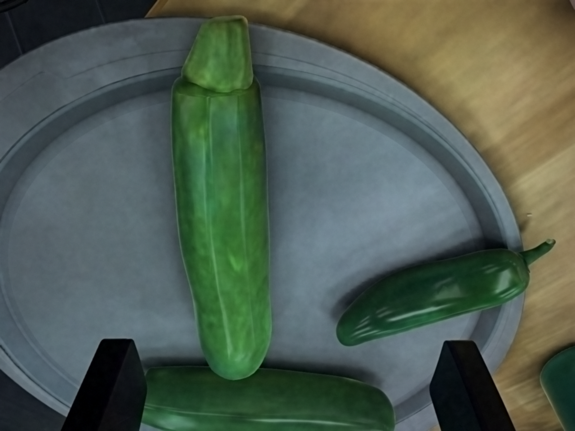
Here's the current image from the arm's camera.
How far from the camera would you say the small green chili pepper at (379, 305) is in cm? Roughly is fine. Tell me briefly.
About 23 centimetres from the camera.
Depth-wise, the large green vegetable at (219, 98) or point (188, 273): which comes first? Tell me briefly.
Pretty sure it's the large green vegetable at (219, 98).
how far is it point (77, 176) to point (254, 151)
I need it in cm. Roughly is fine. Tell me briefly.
~10 centimetres
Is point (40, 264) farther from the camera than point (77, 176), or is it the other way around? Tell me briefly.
It's point (40, 264).
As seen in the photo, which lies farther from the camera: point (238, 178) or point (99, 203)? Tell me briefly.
Point (99, 203) is the farther one.
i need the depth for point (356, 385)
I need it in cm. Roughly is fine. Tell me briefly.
About 27 centimetres from the camera.
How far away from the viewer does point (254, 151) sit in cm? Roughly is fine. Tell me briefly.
Close to 16 centimetres.
